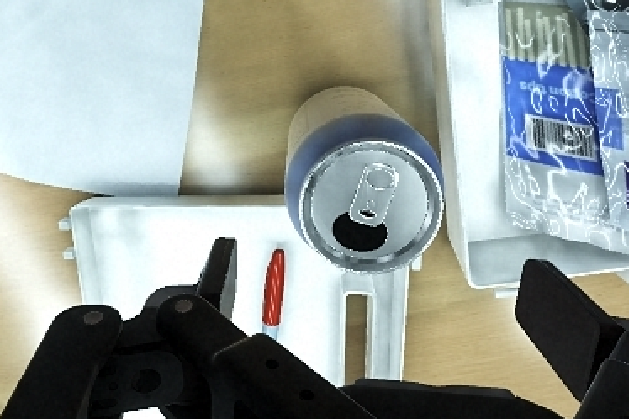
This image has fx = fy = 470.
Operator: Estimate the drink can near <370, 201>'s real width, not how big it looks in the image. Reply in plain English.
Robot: I'd say 6.1 cm.
